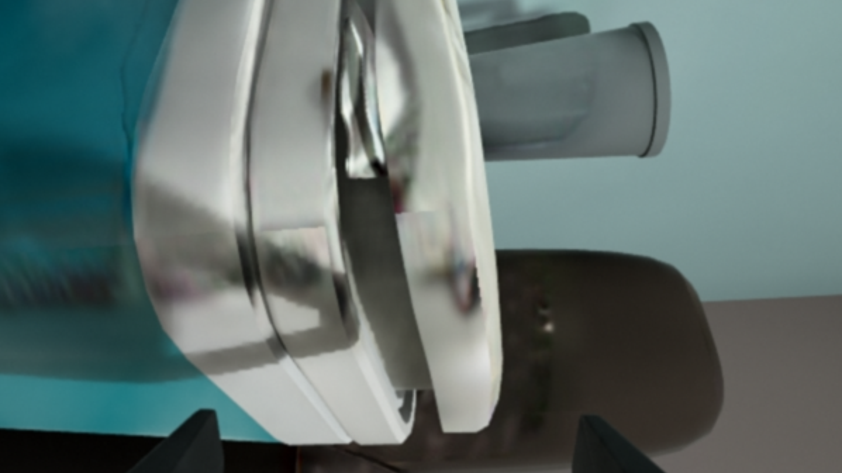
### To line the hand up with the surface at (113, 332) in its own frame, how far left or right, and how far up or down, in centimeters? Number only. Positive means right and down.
(-7, 1)

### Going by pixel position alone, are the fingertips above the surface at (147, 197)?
no

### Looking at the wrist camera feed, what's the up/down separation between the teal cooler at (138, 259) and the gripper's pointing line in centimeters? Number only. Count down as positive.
-1

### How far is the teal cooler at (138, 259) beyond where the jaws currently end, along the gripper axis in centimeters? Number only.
4

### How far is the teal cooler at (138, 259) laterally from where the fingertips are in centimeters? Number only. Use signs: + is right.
-6

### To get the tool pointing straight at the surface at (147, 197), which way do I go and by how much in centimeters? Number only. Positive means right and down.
(-6, -3)

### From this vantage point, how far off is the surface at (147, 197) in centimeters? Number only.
13

